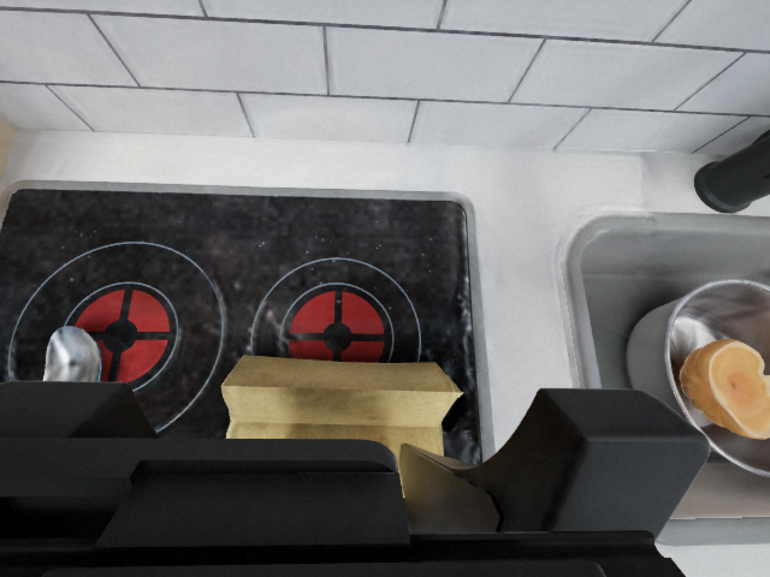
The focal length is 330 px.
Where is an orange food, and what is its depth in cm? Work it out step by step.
Position in the image: (732, 380)
Edges: (715, 424), (753, 348)
Size in pixels = √((753 - 715)² + (424 - 348)²) = 85 px
Real size ≈ 5.7 cm
Distance = focal length × real size / size in pixels = 330 × 5.7 / 85 = 22.1 cm
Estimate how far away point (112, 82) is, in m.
0.170
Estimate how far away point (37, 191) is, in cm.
19.0
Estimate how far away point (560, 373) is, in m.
0.184
